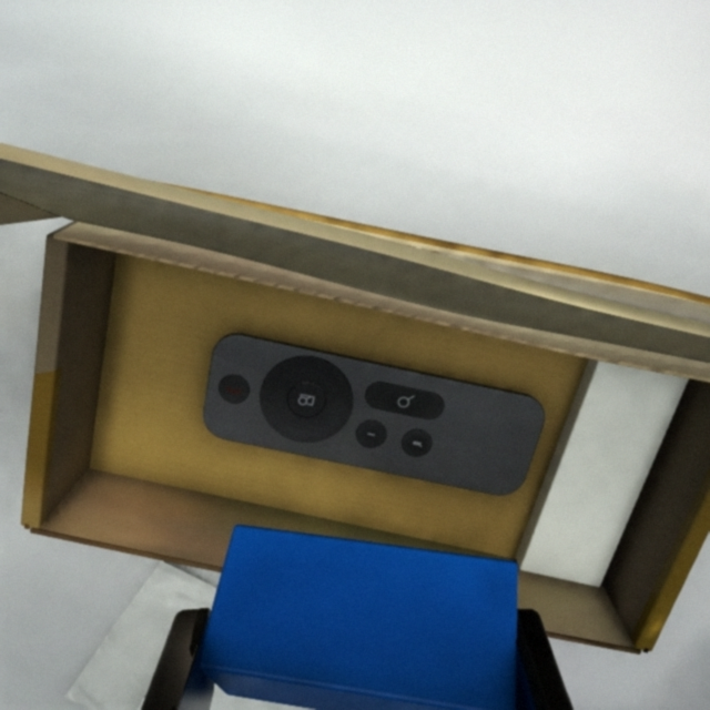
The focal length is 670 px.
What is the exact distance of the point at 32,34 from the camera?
247 mm

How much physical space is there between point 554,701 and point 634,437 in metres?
0.188

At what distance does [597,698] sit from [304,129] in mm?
307

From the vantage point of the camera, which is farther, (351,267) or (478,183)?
(478,183)

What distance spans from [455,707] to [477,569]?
2.5cm

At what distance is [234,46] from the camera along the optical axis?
0.247 metres

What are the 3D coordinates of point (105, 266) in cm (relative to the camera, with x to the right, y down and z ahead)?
(-9.7, -3.4, 26.2)

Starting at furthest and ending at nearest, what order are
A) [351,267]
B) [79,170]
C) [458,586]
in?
[351,267], [458,586], [79,170]

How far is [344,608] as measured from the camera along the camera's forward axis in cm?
13.0

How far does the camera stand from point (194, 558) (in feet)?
0.880

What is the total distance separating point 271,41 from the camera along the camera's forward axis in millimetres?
246

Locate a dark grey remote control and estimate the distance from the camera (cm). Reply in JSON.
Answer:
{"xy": [492, 446], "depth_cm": 28.5}

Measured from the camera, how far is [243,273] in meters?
0.230

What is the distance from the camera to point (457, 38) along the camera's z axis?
9.60 inches

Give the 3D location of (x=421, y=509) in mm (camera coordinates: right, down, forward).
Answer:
(30, 70, 304)

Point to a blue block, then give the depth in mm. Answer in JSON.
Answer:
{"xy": [310, 614], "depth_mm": 130}

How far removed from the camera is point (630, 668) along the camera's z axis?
33.3cm

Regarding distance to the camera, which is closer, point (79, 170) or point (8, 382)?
point (79, 170)

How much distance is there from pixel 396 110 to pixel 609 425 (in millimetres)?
153
